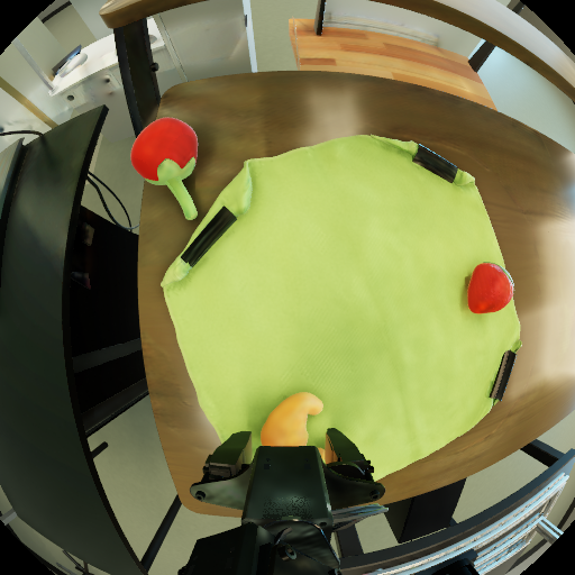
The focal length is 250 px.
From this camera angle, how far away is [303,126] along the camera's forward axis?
0.615 feet

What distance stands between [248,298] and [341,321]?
2.72 inches

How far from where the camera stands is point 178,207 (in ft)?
0.602

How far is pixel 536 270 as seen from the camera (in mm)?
187

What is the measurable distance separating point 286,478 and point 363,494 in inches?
2.24

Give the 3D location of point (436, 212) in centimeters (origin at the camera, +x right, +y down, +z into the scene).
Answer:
(12.6, -6.3, 18.4)

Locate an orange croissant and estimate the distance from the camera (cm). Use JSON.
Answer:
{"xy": [292, 425], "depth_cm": 15.5}

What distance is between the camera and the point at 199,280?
0.180 m

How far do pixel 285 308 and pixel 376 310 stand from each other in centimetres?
6.7

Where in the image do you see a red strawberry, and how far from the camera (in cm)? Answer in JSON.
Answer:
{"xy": [498, 285], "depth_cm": 14.8}

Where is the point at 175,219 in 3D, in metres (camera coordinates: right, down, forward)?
(-0.088, -0.054, 0.183)

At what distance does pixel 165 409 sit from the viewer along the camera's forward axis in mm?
177

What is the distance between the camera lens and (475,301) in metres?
0.166

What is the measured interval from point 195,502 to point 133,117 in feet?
1.154

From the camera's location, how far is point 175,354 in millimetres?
179

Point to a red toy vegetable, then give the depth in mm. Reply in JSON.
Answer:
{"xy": [173, 142], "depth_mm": 140}

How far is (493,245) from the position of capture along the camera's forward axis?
0.604 ft
